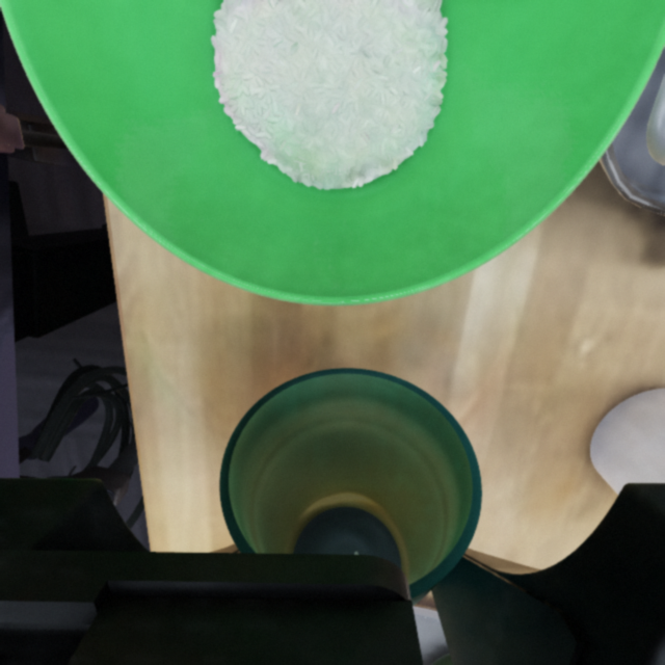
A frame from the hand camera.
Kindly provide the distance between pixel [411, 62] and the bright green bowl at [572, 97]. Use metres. About 0.06 m
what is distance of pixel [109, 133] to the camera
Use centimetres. About 10 cm
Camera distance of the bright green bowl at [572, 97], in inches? About 4 in
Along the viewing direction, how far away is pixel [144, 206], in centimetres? About 10 cm
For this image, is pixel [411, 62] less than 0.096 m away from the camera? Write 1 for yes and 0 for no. 0
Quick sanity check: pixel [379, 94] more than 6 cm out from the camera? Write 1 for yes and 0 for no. 1
